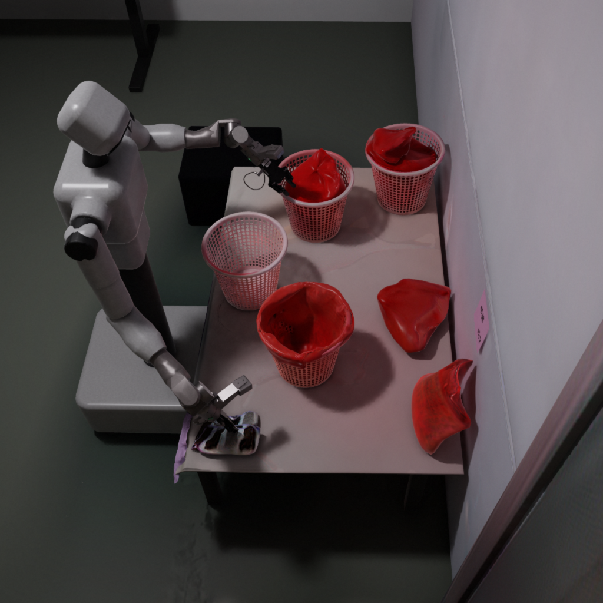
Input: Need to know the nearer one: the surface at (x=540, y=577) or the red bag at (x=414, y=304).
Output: the surface at (x=540, y=577)
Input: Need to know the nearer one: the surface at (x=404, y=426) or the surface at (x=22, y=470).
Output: the surface at (x=404, y=426)
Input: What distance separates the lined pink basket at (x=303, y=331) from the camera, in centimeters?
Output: 246cm
